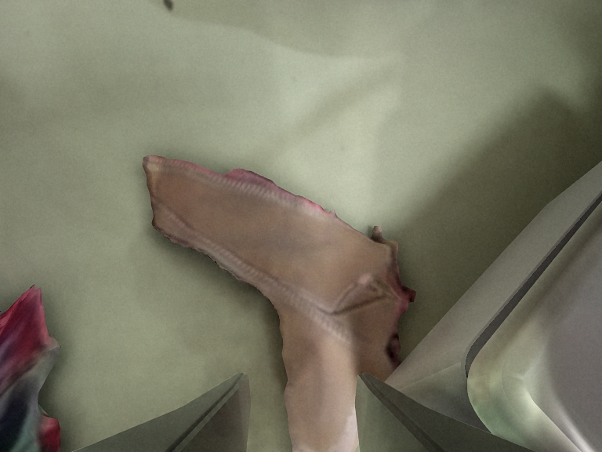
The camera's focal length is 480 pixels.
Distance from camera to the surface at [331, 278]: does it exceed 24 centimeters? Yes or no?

No.

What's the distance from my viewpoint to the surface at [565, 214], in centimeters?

12.5 centimeters.

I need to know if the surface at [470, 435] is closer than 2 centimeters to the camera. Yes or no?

No.

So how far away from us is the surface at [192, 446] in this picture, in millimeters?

61 millimeters.

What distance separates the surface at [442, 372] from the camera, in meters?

0.097 meters.

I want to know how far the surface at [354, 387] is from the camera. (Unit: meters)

0.163 meters.

